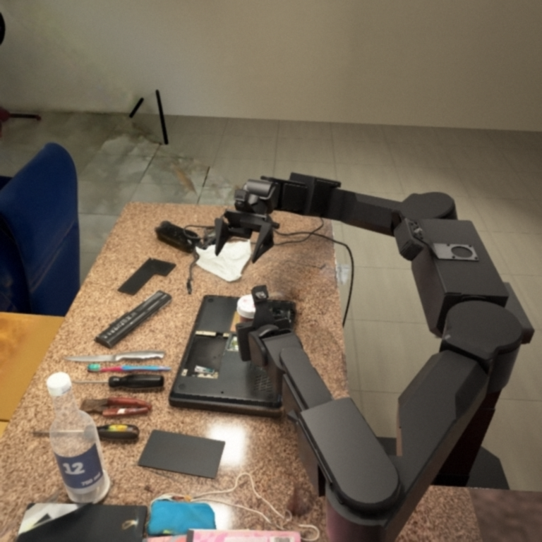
- Tell me how far into the scene the clear bottle @ <77, 461> sits, measured from the camera. Use cm. Just the number.
= 83.4
- Work out how far the crumpled white cloth @ <234, 254> is from the camera's viewpoint. Use cm. Just the number.
= 147.2
- Between the black rectangular panel @ <209, 451> and the black laptop battery @ <123, 329>, how much farther out is the latter? Use cm. Just the number.
= 24.0
- The spot at pixel <217, 214> — depth? Use cm. Just the number.
= 172.2
- I'd like the distance from the camera to the steel knife @ <98, 358>. Use cm. Just the number.
= 118.8
